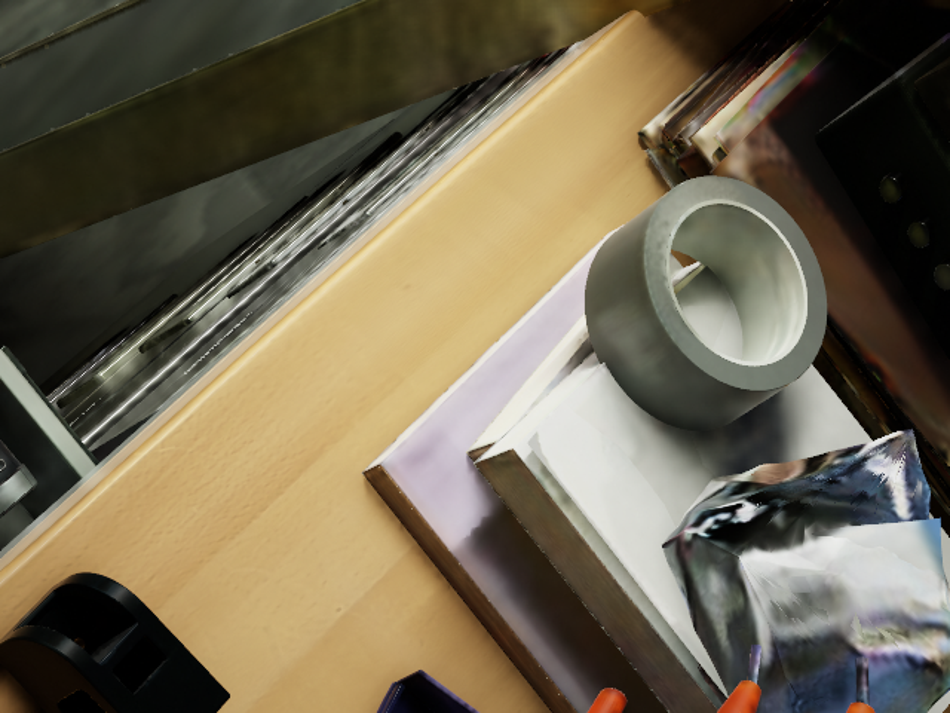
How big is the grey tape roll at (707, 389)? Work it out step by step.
Actual size ~ 10.3 cm
Opposite edges: (638, 213), (774, 394)
Apparent size = sqrt((774 - 638)**2 + (394 - 213)**2) = 226 px
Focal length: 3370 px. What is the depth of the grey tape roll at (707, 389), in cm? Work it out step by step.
Distance from the camera = focal length * actual size / apparent size = 3370 * 10.3 / 226 = 153.6 cm
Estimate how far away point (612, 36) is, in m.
1.722
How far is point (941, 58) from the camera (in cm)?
164.0
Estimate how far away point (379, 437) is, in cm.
155.8
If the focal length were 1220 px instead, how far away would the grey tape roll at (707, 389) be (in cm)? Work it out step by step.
Distance from the camera = focal length * actual size / apparent size = 1220 * 10.3 / 226 = 55.6 cm
